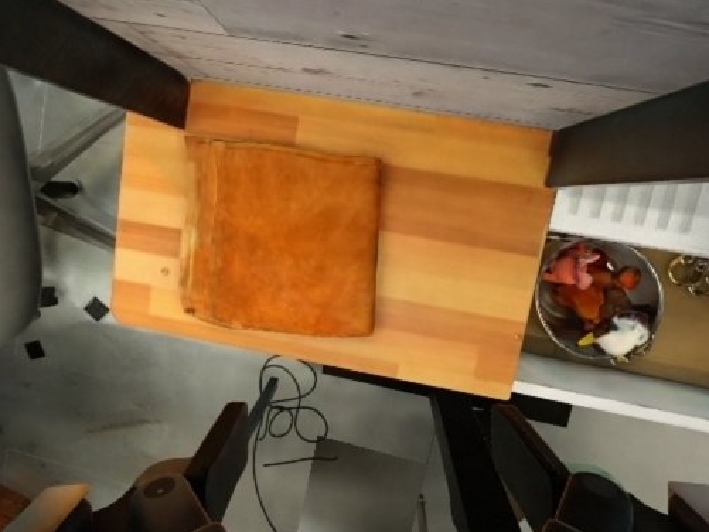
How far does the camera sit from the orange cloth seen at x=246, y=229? 34cm from the camera.
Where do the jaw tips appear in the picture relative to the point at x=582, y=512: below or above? In the picture, the jaw tips are above the point at x=582, y=512.
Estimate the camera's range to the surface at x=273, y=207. Looks like 33cm.
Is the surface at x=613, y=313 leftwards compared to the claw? No.
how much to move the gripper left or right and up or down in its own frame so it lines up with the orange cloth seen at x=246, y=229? Go 10cm left and 6cm up.
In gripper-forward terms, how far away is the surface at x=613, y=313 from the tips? Roughly 23cm ahead of the tips.
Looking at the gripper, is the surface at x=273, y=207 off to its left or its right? From what I can see, left.
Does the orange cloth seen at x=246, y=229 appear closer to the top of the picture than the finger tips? Yes.
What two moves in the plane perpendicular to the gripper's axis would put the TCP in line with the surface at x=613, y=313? Move 26cm right and 2cm down.
